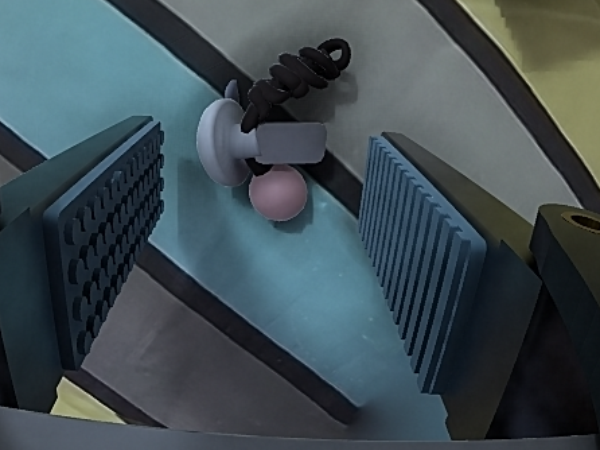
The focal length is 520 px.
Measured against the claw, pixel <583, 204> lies right.
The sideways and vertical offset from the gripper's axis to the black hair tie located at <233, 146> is 0.7 cm left and 0.5 cm up.
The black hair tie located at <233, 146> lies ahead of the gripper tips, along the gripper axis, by 0.7 cm.
